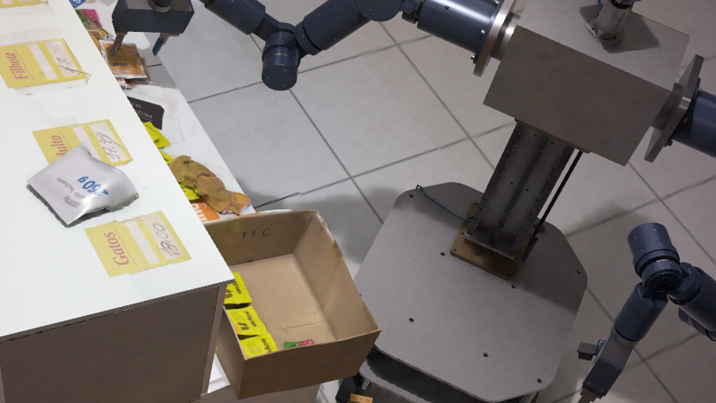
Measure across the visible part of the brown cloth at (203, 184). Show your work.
Actual size: about 18.7 cm
Edge pixels: (171, 162), (242, 211)
Apparent size = sqrt((242 - 171)^2 + (211 - 162)^2) = 86 px
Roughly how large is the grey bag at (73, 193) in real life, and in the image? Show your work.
Actual size: about 12.3 cm
Edge pixels: (52, 208), (112, 166)
Apparent size = sqrt((112 - 52)^2 + (208 - 166)^2) = 73 px
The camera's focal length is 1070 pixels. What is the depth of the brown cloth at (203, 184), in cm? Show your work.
Distance = focal length * actual size / apparent size = 1070 * 18.7 / 86 = 232.7 cm
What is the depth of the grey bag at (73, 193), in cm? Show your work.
Distance = focal length * actual size / apparent size = 1070 * 12.3 / 73 = 180.3 cm
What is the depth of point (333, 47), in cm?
366.7
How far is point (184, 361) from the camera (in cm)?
188.2
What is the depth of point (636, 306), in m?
1.74
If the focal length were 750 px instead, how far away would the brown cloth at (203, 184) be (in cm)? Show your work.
Distance = focal length * actual size / apparent size = 750 * 18.7 / 86 = 163.1 cm
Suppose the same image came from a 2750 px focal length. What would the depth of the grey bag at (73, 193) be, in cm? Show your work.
Distance = focal length * actual size / apparent size = 2750 * 12.3 / 73 = 463.4 cm
